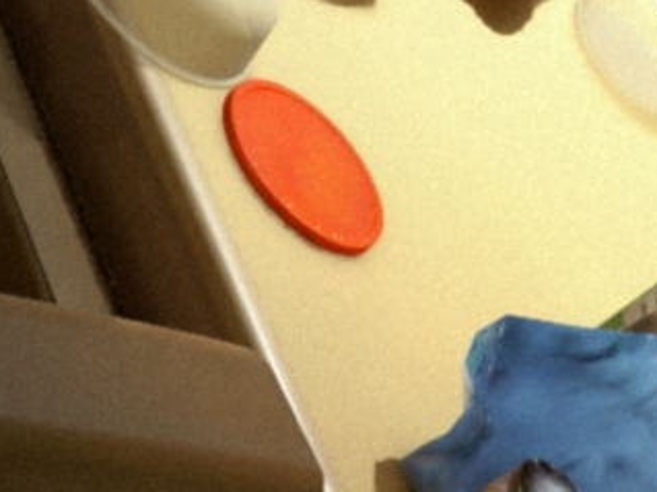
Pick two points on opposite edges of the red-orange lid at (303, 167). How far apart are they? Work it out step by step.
Real span ≈ 15.7 cm
Opposite edges: (236, 86), (370, 248)
Apparent span = sqrt((370 - 236)^2 + (248 - 86)^2) = 210 px
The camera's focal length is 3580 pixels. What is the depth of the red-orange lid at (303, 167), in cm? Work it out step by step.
Depth = focal length * real span / apparent span = 3580 * 15.7 / 210 = 267.6 cm
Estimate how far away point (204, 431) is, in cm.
223.0
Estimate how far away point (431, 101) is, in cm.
294.2
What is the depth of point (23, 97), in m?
2.617
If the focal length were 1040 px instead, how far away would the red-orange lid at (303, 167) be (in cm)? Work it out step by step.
Depth = focal length * real span / apparent span = 1040 * 15.7 / 210 = 77.8 cm
